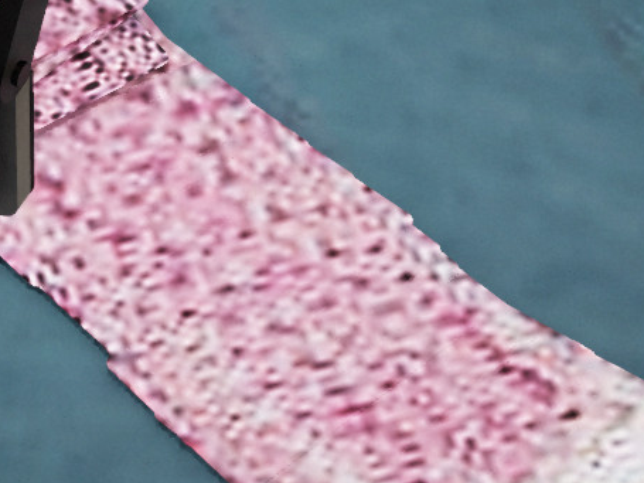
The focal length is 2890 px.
pixel (559, 194) z distance from camera - 32 inches
the pink card located at (41, 65) z distance from camera - 33 inches
pixel (483, 244) z distance from camera - 32 inches
